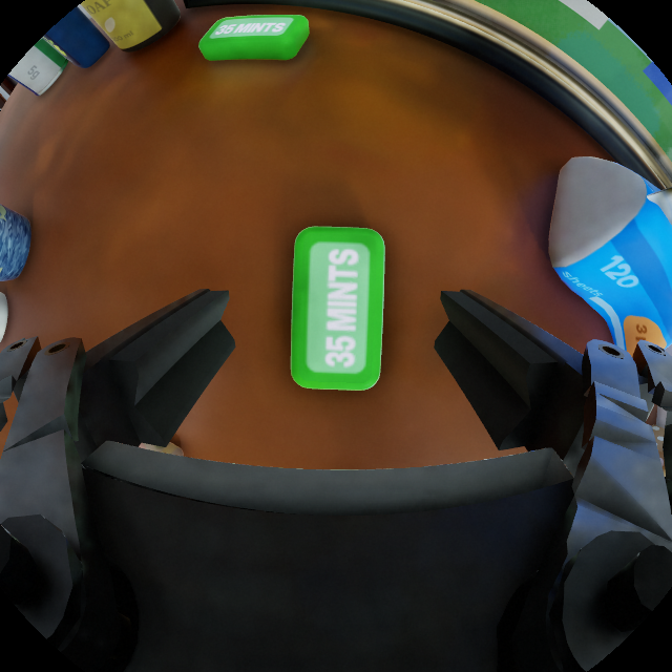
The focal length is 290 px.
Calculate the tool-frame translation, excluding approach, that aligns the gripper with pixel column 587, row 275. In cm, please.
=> Move 15 cm right and 2 cm up.
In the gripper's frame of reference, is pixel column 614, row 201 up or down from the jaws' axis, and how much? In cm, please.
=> Shift 6 cm up.
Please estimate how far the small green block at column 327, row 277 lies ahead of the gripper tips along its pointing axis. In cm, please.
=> About 3 cm.
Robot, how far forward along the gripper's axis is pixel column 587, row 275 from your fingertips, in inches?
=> 1 in from the fingertips.
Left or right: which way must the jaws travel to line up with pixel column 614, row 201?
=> Right!
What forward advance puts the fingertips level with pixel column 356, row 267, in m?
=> Still 0.03 m.
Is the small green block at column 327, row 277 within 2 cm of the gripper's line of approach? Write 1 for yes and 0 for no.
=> 1
